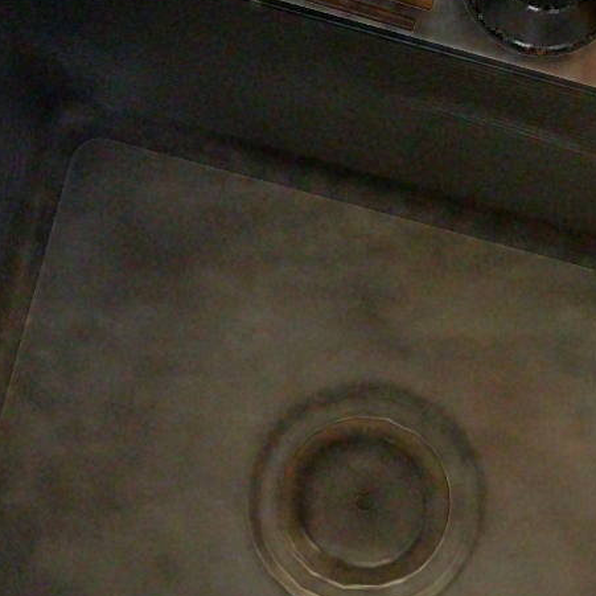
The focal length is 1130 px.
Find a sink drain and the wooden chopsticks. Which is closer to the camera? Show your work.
Sink drain: at (341, 514), depth ≈ 57.5 cm
Wooden chopsticks: at (374, 12), depth ≈ 36.4 cm
Comparison: 36.4 < 57.5
Closer to the camera: wooden chopsticks
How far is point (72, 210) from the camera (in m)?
0.542
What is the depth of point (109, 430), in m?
0.541
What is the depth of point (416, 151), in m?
0.483
